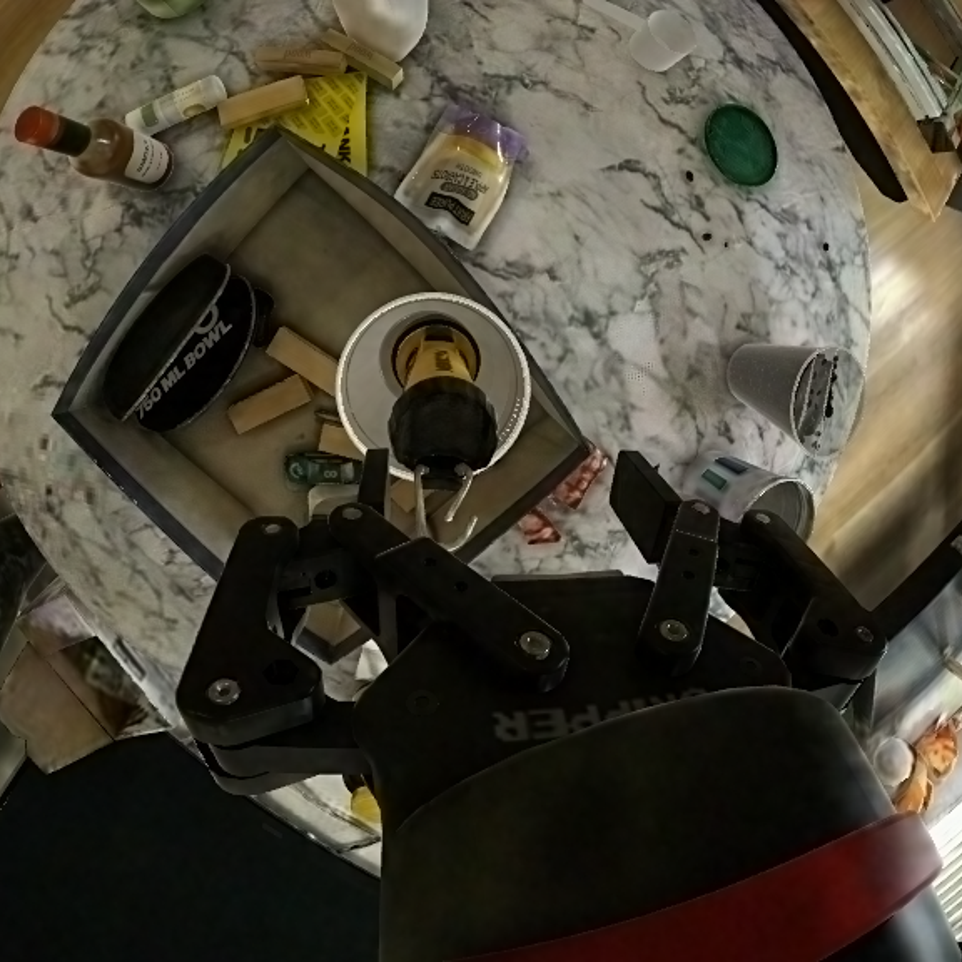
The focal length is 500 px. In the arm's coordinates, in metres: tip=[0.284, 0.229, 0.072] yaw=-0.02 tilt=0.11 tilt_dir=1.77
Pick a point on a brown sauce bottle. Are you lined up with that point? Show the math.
Brown sauce bottle: pixel (124, 167)
Spot straight below the gripper: (480, 419)
Offset right in the picture ~ -0.254 m
Offset up in the picture ~ 0.172 m
Picture right, in the arm's axes = (cos(yaw), sin(yaw)) = (cos(-0.02), sin(-0.02)) = (1.000, -0.020)
Picture up, in the arm's axes = (-sin(yaw), cos(yaw)) = (0.020, 1.000)
Move = offset right * picture right + offset up * picture up = -0.254 * (1.000, -0.020) + 0.172 * (0.020, 1.000) = (-0.251, 0.177) m
New position = tip + move = (0.284, 0.229) + (-0.251, 0.177) = (0.033, 0.406) m
Length of the move = sqrt((-0.251)**2 + 0.177**2) = 0.307 m
Lined up (within 0.02 m)? 0.307 >= 0.02, so no
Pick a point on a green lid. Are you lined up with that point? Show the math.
Green lid: pixel (740, 159)
Spot straight below the gripper: (480, 419)
Offset right in the picture ~ 0.275 m
Offset up in the picture ~ 0.219 m
Picture right, in the arm's axes = (cos(yaw), sin(yaw)) = (cos(-0.02), sin(-0.02)) = (1.000, -0.020)
Picture up, in the arm's axes = (-sin(yaw), cos(yaw)) = (0.020, 1.000)
Move = offset right * picture right + offset up * picture up = 0.275 * (1.000, -0.020) + 0.219 * (0.020, 1.000) = (0.279, 0.213) m
New position = tip + move = (0.284, 0.229) + (0.279, 0.213) = (0.563, 0.442) m
Length of the move = sqrt(0.279**2 + 0.213**2) = 0.351 m
Lined up (within 0.02 m)? 0.351 >= 0.02, so no
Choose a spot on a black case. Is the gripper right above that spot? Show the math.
Black case: pixel (179, 379)
Spot straight below the gripper: (480, 419)
Offset right in the picture ~ -0.236 m
Offset up in the picture ~ -0.010 m, after correcting for the viewing angle (in raw pixels, the point is above the landing spot)
Picture right, in the arm's axes = (cos(yaw), sin(yaw)) = (cos(-0.02), sin(-0.02)) = (1.000, -0.020)
Picture up, in the arm's axes = (-sin(yaw), cos(yaw)) = (0.020, 1.000)
Move = offset right * picture right + offset up * picture up = -0.236 * (1.000, -0.020) + (-0.010) * (0.020, 1.000) = (-0.236, -0.005) m
New position = tip + move = (0.284, 0.229) + (-0.236, -0.005) = (0.048, 0.224) m
Length of the move = sqrt((-0.236)**2 + (-0.005)**2) = 0.236 m
Lined up (within 0.02 m)? 0.236 >= 0.02, so no
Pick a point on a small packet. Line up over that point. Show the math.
Small packet: pixel (458, 157)
Spot straight below the gripper: (480, 419)
Offset right in the picture ~ 0.001 m
Offset up in the picture ~ 0.167 m
Picture right, in the arm's axes = (cos(yaw), sin(yaw)) = (cos(-0.02), sin(-0.02)) = (1.000, -0.020)
Picture up, in the arm's axes = (-sin(yaw), cos(yaw)) = (0.020, 1.000)
Move = offset right * picture right + offset up * picture up = 0.001 * (1.000, -0.020) + 0.167 * (0.020, 1.000) = (0.004, 0.167) m
New position = tip + move = (0.284, 0.229) + (0.004, 0.167) = (0.288, 0.396) m
Length of the move = sqrt(0.004**2 + 0.167**2) = 0.167 m
Already lined up (within 0.02 m)? 0.167 >= 0.02, so no
